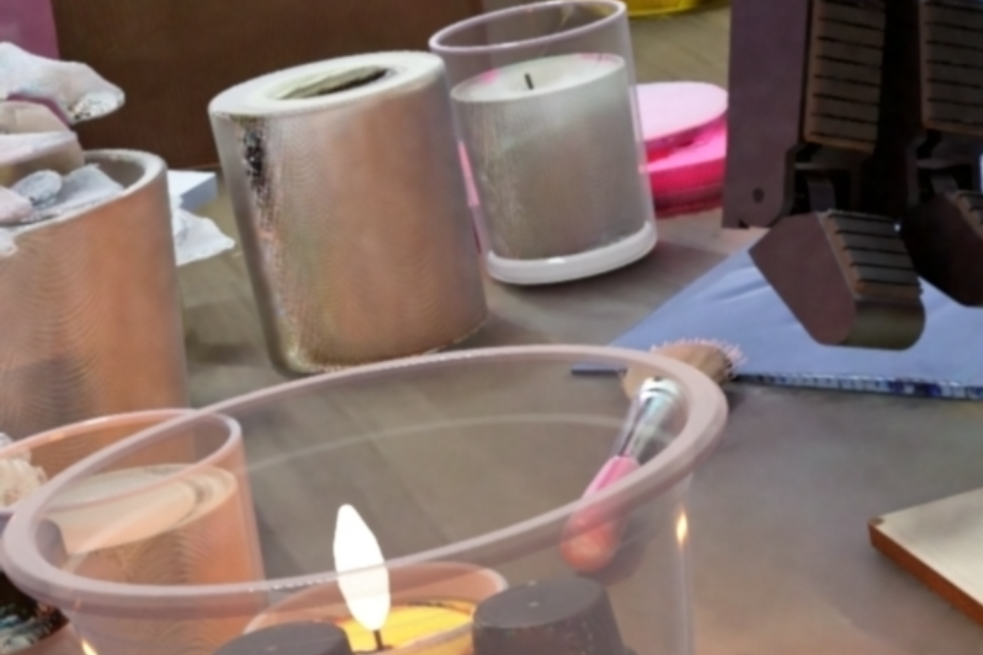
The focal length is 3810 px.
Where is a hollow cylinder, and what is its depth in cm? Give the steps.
Pixel: (361, 258)
Edges: (238, 233), (467, 191)
Apparent size = √((467 − 238)² + (233 − 191)²) = 233 px
Physical size ≈ 5.7 cm
Depth = focal length × physical size / apparent size = 3810 × 5.7 / 233 = 93.2 cm
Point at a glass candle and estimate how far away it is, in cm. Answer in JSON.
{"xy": [571, 69], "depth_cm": 97.0}
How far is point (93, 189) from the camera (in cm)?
80.2
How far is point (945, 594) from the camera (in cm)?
70.9
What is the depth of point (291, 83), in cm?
95.9
